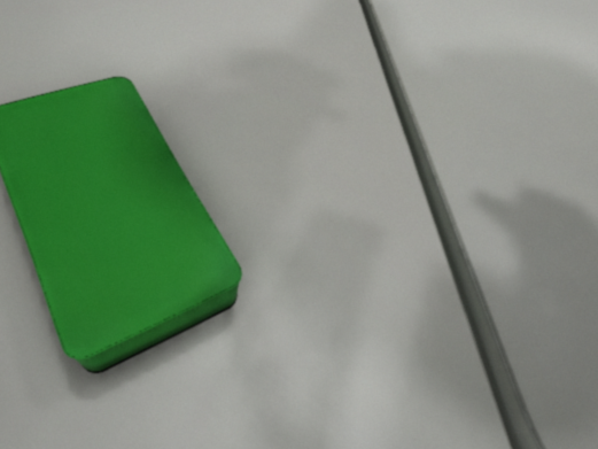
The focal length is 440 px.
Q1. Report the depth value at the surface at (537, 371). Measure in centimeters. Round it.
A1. Close to 16 cm.

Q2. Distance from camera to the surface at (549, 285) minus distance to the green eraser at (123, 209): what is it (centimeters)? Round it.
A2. By about 3 cm.

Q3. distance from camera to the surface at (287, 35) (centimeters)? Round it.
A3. Around 24 cm.

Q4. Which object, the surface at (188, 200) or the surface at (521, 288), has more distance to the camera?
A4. My answer is the surface at (521, 288).

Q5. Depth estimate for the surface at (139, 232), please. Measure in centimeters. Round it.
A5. About 14 cm.

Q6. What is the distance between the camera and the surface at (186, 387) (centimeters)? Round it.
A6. Roughly 14 cm.

